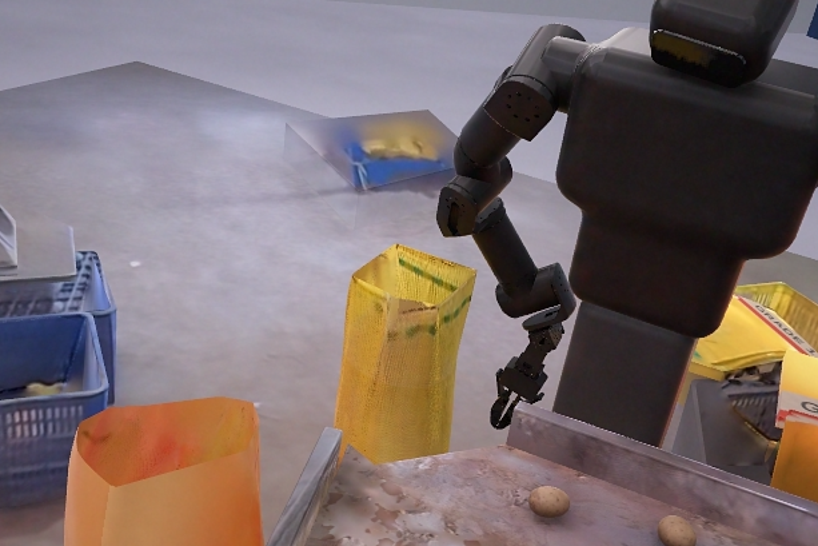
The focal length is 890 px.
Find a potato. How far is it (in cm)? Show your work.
Location: (554, 507)
Edges: (528, 501), (569, 501)
Size in pixels = 569 − 528 = 41 px
Real size ≈ 4.8 cm
Distance = focal length × real size ÷ size in pixels = 890 × 4.8 ÷ 41 = 104.2 cm
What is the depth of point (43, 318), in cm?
213.9
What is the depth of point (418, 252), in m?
1.774
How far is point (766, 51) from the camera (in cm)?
104.3
